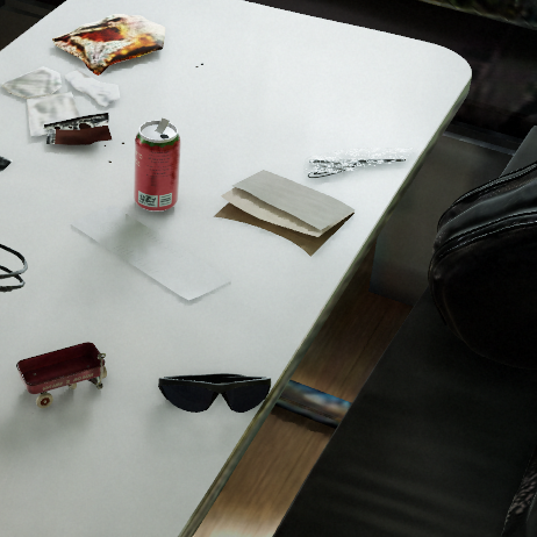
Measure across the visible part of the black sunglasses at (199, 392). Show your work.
Real span ≈ 12.9 cm
Edges: (161, 392), (268, 392)
Span in pixels = 268 − 161 = 107 px
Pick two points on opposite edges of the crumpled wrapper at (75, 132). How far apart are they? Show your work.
Real span ≈ 9.9 cm
Edges: (46, 138), (108, 126)
Span in pixels = √((108 − 46)² + (138 − 126)²) = 63 px
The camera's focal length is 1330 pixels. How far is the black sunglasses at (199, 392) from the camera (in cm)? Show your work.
Distance = focal length × real span ÷ span in pixels = 1330 × 12.9 ÷ 107 = 160.3 cm
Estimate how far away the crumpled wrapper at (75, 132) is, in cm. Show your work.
Distance = focal length × real span ÷ span in pixels = 1330 × 9.9 ÷ 63 = 209.0 cm
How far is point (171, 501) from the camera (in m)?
1.47
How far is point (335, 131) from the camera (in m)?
2.14
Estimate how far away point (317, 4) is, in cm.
301.6
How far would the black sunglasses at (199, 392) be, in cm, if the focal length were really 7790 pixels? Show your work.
Distance = focal length × real span ÷ span in pixels = 7790 × 12.9 ÷ 107 = 939.2 cm
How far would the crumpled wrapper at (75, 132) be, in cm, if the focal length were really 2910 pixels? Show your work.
Distance = focal length × real span ÷ span in pixels = 2910 × 9.9 ÷ 63 = 457.3 cm
